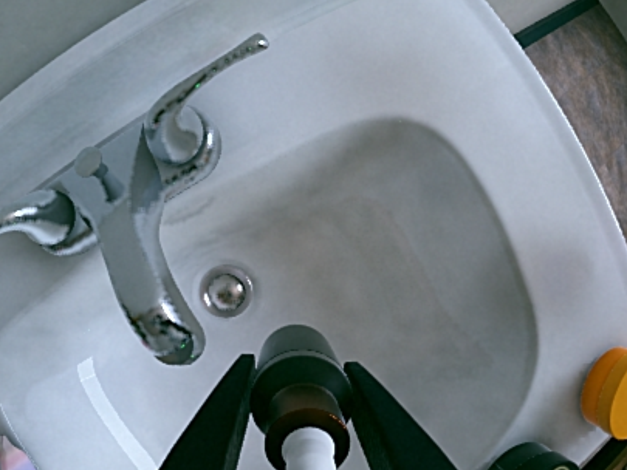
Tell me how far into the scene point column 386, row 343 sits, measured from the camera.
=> Estimated at 35.5 cm.
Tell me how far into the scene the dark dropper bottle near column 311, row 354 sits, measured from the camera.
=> Estimated at 12.8 cm.
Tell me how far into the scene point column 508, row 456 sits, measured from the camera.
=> Estimated at 24.3 cm.
